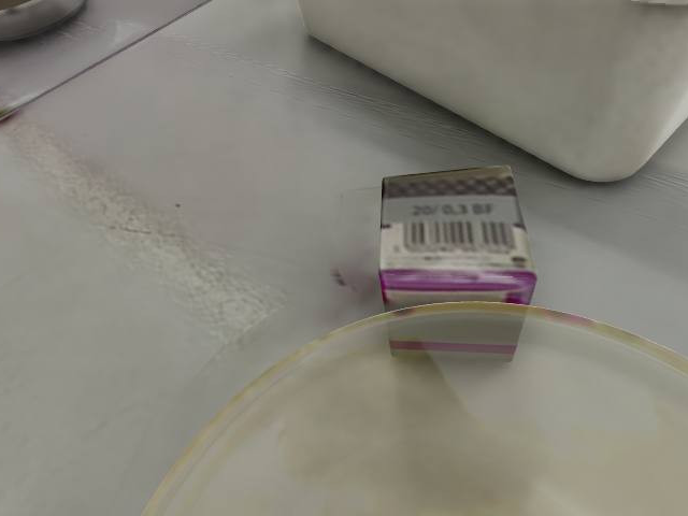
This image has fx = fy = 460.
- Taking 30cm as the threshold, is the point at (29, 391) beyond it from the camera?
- no
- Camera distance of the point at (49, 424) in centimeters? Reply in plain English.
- Approximately 12.4cm.
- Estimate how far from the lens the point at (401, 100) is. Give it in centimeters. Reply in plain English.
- 18.8cm, roughly.
